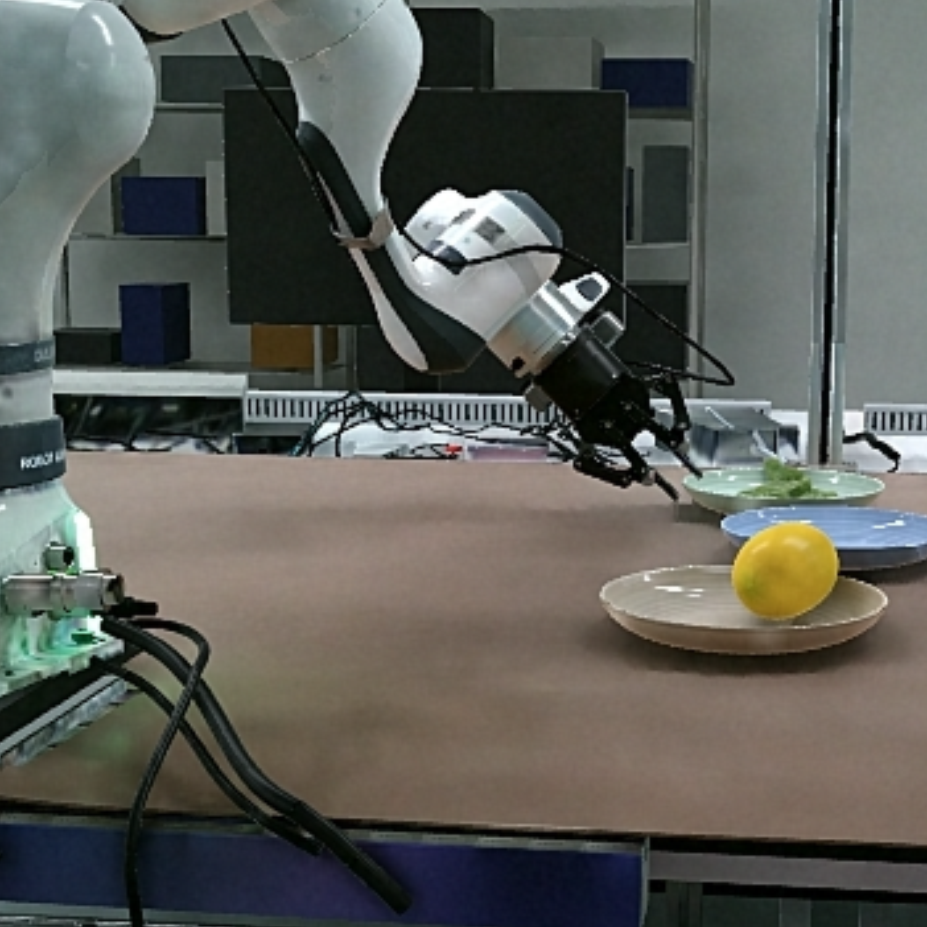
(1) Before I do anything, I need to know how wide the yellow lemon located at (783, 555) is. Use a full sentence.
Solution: Measured across, the yellow lemon located at (783, 555) comes to 0.3 feet.
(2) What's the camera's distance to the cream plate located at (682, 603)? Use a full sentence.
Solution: From the look of it, the cream plate located at (682, 603) is 4.1 feet from the camera.
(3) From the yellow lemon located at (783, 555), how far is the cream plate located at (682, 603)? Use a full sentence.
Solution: Measured point to point, the yellow lemon located at (783, 555) and the cream plate located at (682, 603) are 0.3 feet apart.
